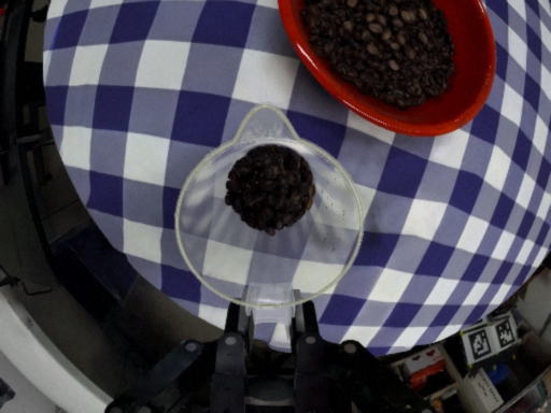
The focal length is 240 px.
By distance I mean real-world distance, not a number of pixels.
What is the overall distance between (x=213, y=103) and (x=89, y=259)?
0.80 meters

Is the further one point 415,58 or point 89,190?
point 89,190

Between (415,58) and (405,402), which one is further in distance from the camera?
(415,58)

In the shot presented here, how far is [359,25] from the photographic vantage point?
0.13 metres

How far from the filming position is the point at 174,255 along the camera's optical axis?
21.2cm

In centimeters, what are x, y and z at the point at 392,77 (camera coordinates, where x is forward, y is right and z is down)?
(14.3, 8.5, -9.3)

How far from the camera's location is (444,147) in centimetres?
17.8

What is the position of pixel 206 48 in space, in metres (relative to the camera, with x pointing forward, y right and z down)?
(0.151, -0.053, -0.121)

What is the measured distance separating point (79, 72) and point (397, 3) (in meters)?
0.28

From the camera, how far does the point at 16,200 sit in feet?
0.59

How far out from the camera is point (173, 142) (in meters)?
0.18

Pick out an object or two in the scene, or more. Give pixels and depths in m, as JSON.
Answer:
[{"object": "coffee beans", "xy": [361, 56], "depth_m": 0.138}, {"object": "red bowl", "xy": [472, 93], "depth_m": 0.116}]

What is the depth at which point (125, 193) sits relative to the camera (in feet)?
0.62

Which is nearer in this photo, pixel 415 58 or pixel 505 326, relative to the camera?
pixel 415 58

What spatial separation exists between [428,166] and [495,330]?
1.75 meters

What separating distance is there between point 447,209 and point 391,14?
0.608 feet

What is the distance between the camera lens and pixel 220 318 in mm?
241

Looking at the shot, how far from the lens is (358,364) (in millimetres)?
83
